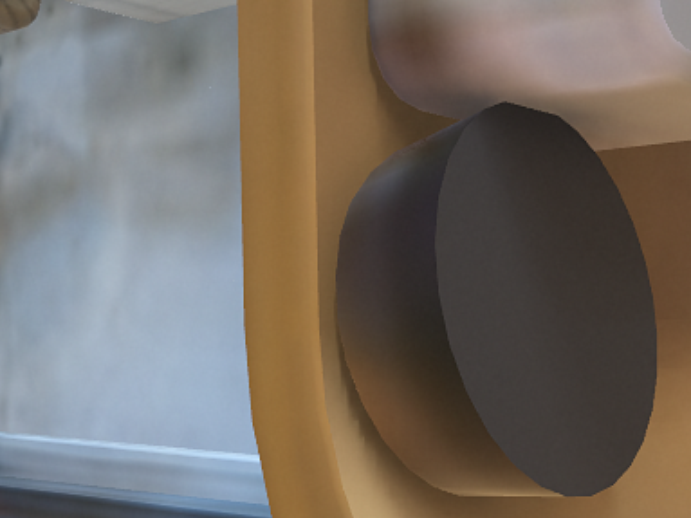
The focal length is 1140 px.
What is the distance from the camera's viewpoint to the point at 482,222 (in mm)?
158

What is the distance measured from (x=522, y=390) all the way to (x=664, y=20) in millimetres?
52

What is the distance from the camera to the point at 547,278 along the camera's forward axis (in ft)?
0.548

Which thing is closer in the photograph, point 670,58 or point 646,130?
point 670,58

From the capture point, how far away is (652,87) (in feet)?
0.518

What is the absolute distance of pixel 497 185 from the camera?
0.532 feet

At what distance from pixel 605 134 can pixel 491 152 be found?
42mm

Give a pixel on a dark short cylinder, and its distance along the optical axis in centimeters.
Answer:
[488,253], 15.7 centimeters

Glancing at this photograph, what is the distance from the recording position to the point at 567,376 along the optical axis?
0.544ft

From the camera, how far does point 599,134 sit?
19.7 cm

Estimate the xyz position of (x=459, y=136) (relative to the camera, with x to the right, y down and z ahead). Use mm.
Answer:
(16, -17, 158)

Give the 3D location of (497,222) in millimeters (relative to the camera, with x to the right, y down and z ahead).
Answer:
(21, -5, 160)

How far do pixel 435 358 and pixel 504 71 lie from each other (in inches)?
1.64

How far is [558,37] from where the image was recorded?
0.150 metres

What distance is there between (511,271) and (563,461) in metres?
0.028

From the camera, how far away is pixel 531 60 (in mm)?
155

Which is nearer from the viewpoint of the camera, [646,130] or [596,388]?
[596,388]

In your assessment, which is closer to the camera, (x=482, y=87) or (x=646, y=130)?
(x=482, y=87)
